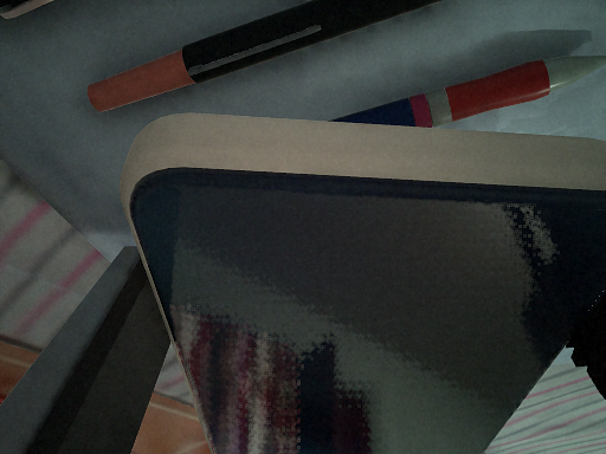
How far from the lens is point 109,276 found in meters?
0.08

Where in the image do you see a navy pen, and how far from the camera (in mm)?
[482, 92], 138 mm

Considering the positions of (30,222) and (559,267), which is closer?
(559,267)

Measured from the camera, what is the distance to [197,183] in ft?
0.20

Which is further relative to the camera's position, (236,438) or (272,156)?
(236,438)

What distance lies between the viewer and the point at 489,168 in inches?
2.53

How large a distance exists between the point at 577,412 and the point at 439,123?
293mm

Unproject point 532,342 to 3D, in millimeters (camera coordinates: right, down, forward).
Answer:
(41, 21, 91)

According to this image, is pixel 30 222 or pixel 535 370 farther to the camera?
pixel 30 222

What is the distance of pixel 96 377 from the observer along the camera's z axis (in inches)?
2.42

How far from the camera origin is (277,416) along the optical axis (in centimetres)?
11.5

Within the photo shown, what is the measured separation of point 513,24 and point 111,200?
14.0cm

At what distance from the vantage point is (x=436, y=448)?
13.1 centimetres

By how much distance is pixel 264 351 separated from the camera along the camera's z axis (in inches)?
3.65

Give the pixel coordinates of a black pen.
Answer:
(276, 32)

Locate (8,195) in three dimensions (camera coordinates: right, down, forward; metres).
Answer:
(-0.109, -0.012, 0.188)

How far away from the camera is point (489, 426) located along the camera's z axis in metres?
0.12

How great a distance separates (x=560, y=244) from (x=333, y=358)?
45mm

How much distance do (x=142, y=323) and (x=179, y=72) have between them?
77 mm
